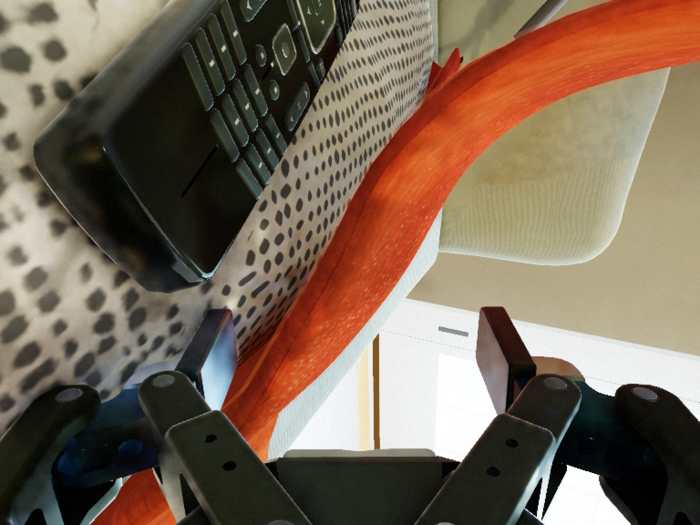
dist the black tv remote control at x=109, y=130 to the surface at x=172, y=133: 1.7 cm
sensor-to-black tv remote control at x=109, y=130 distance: 10.3 cm
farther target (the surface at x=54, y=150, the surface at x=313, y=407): The surface at x=313, y=407
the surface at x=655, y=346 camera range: 168.3 cm
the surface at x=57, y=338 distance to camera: 12.0 cm
